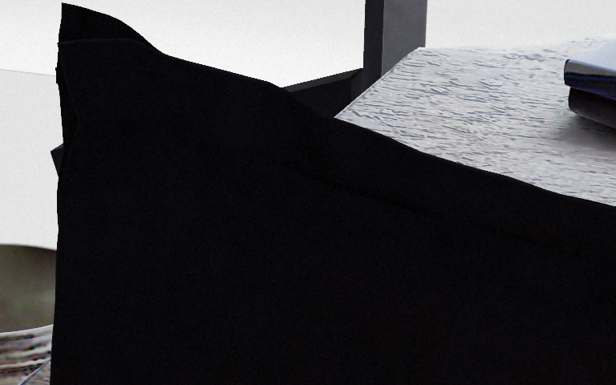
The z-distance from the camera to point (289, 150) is 85.4 centimetres.
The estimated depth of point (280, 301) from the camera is 86.9 centimetres.
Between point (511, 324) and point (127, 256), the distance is 19.1 centimetres.
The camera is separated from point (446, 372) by 83.0 centimetres.
